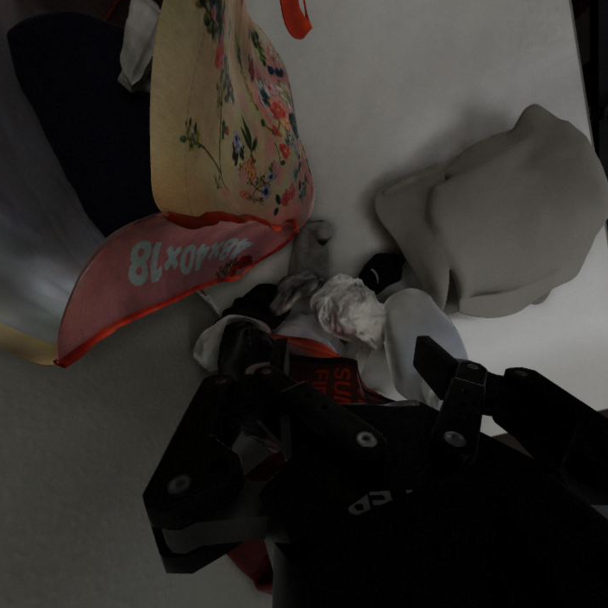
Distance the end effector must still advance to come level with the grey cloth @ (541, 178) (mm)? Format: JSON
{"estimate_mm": 243}
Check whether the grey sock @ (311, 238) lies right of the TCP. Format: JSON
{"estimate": false}
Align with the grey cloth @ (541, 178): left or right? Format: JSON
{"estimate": "right"}
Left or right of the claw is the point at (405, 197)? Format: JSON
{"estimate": "right"}
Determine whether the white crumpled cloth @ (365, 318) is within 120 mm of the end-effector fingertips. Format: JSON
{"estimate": false}
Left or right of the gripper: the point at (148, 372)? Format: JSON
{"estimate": "left"}
